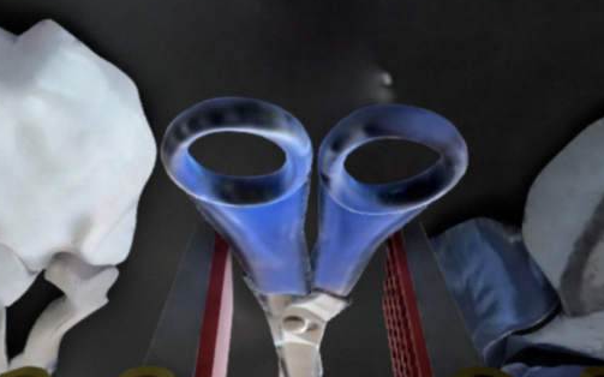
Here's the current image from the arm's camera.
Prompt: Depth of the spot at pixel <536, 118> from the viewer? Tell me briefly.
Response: The depth is 28.4 cm.

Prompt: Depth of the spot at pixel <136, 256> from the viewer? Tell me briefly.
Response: The depth is 34.1 cm.

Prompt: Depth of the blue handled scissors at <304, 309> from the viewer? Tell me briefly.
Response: The depth is 21.7 cm.

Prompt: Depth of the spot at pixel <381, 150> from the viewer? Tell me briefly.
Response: The depth is 29.8 cm.

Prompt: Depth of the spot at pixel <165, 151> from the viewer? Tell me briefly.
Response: The depth is 16.5 cm.

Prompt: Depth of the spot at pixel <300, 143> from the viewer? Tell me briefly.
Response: The depth is 16.4 cm.

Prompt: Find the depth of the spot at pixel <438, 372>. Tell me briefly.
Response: Its depth is about 15.4 cm.

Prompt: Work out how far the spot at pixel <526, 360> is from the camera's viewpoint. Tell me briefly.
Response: Roughly 32.7 cm.

